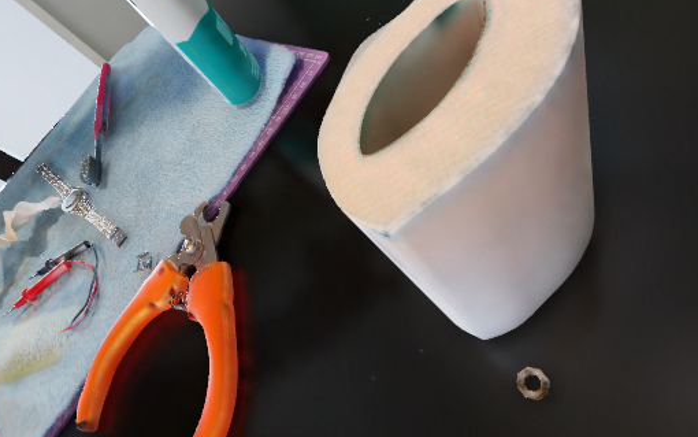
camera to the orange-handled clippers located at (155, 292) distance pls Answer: Approx. 25.1 cm.
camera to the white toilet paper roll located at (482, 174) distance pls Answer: Approx. 9.4 cm.
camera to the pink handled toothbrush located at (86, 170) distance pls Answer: Approx. 34.4 cm.
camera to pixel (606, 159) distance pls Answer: Approx. 18.3 cm.
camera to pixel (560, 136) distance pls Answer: Approx. 10.6 cm.
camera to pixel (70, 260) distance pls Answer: Approx. 31.6 cm.
